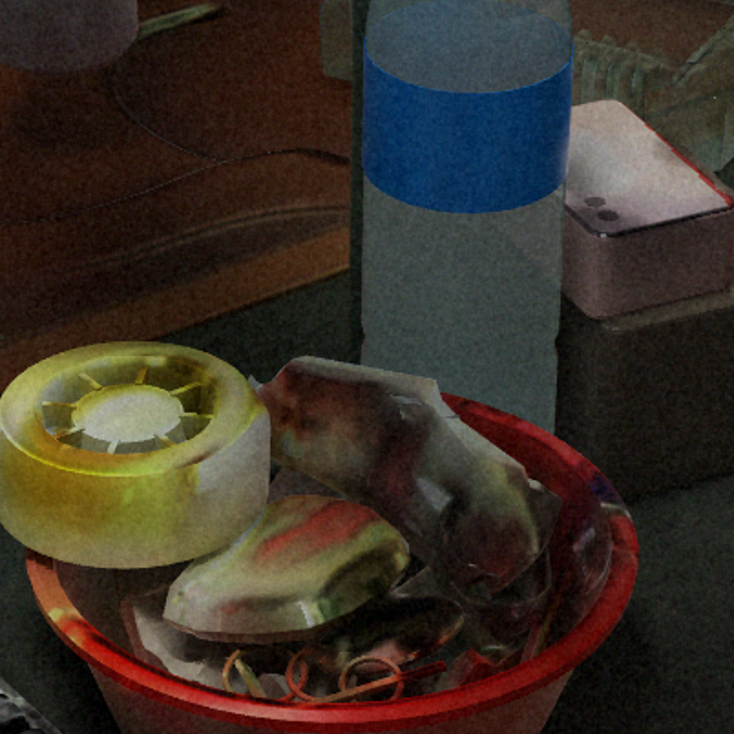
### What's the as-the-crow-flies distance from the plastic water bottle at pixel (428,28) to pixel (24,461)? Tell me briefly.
Estimated: 17.4 cm.

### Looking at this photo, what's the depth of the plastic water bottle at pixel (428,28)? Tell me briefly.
The depth is 115.6 cm.

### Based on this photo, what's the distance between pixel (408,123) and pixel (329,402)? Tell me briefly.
My estimate is 8.8 cm.

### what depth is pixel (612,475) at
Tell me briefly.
Close to 125.6 cm.

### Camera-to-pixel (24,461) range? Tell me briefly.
It's 111.4 cm away.

